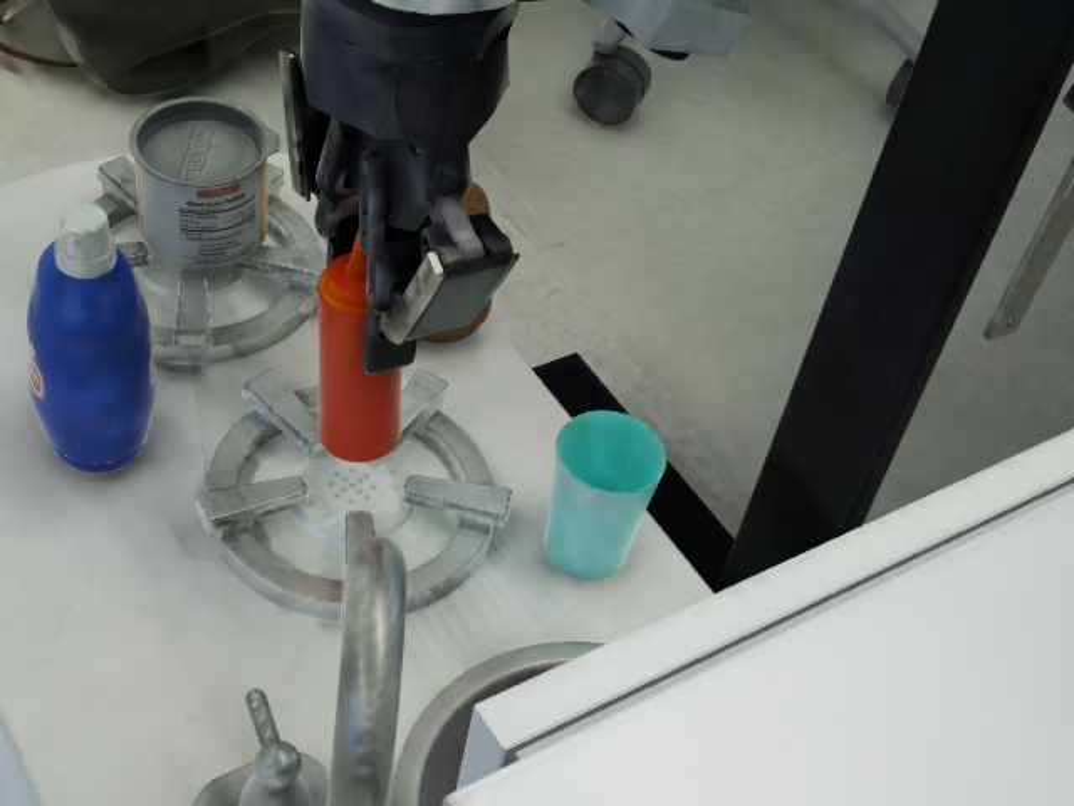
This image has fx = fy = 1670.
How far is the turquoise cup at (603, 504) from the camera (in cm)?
76.6
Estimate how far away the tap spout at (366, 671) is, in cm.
52.0
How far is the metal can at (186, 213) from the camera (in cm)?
80.2
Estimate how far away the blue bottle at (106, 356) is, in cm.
70.0
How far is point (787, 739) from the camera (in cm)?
25.6
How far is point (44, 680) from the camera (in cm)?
67.8
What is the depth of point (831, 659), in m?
0.268
